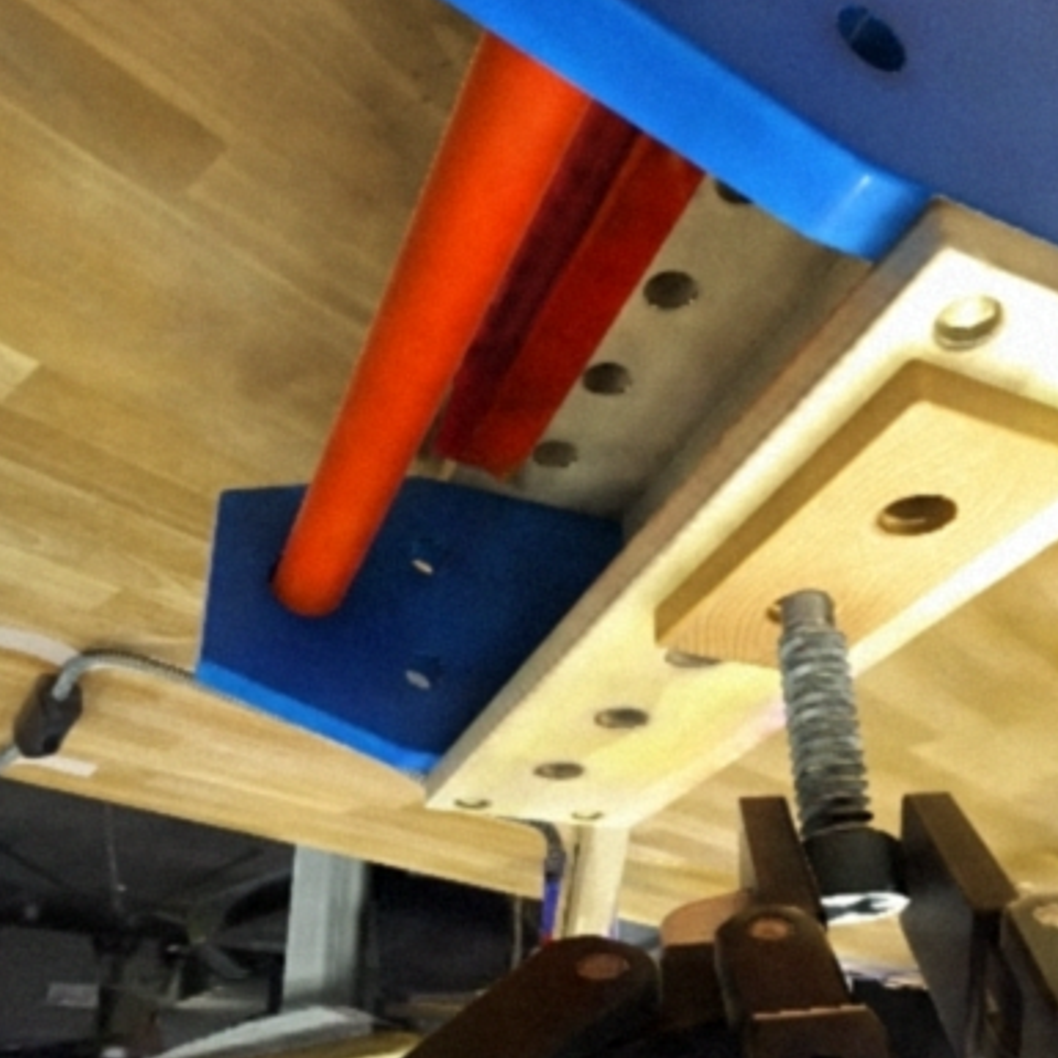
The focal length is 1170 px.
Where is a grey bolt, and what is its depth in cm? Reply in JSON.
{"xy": [817, 671], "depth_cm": 18.0}
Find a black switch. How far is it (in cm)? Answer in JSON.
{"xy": [31, 724], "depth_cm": 53.5}
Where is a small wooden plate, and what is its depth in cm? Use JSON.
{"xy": [941, 457], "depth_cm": 18.6}
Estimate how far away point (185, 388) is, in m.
0.355
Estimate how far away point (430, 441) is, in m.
0.385
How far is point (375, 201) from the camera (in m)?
0.295
